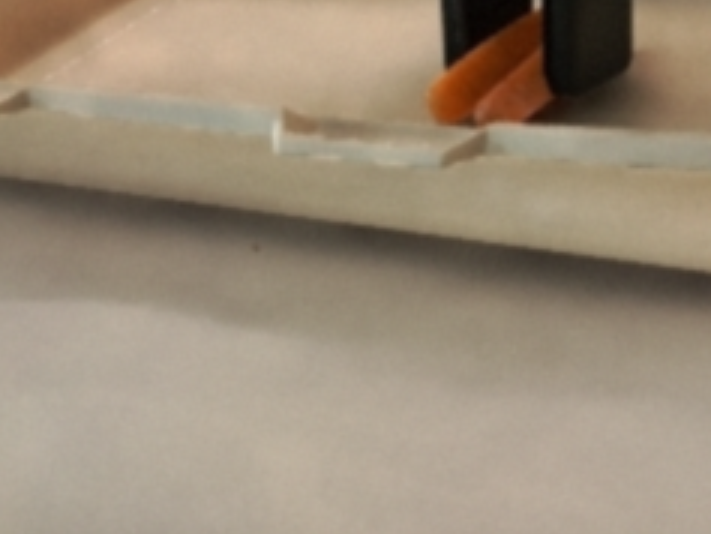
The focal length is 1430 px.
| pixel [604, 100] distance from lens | 27.2 cm |
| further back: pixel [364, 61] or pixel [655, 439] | pixel [364, 61] |
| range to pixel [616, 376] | 20.0 cm |
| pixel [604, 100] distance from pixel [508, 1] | 2.9 cm |
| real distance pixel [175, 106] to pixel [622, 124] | 8.4 cm |
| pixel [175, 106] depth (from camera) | 22.8 cm |
